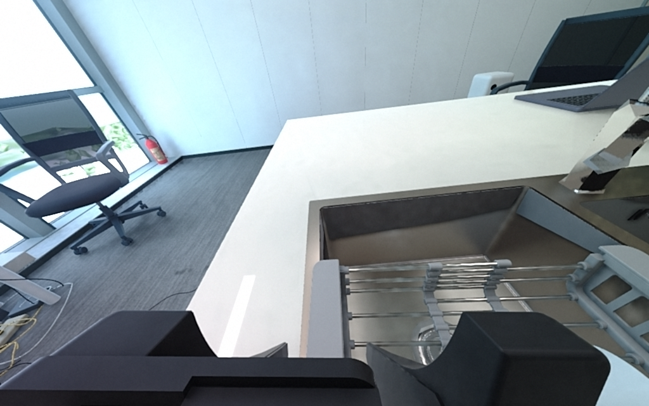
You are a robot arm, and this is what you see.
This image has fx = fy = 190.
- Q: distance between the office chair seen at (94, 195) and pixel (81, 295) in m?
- 0.651 meters.
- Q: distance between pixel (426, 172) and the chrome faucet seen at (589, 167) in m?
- 0.228 meters.
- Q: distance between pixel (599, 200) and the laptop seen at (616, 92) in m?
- 0.557 meters.
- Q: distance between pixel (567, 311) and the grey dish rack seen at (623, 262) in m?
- 0.144 meters.
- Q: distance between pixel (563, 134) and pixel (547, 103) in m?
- 0.305 meters.
